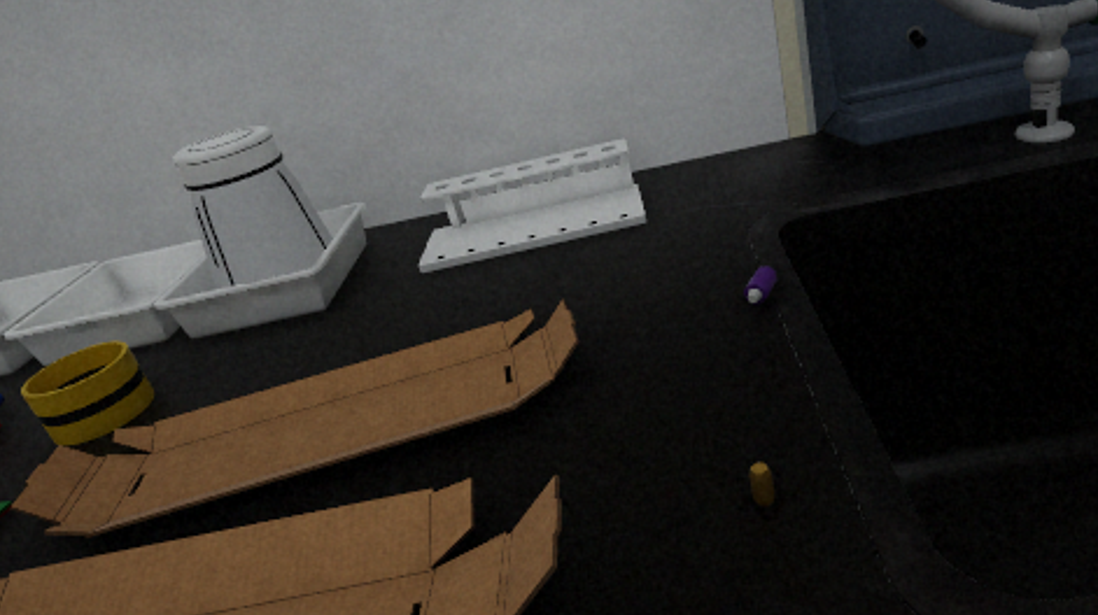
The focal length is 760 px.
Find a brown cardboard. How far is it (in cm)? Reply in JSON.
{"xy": [213, 464], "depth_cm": 54.7}
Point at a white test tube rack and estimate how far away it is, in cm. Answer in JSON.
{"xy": [576, 208], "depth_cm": 83.2}
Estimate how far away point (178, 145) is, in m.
0.922
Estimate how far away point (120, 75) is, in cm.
88.5
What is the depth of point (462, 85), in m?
0.886
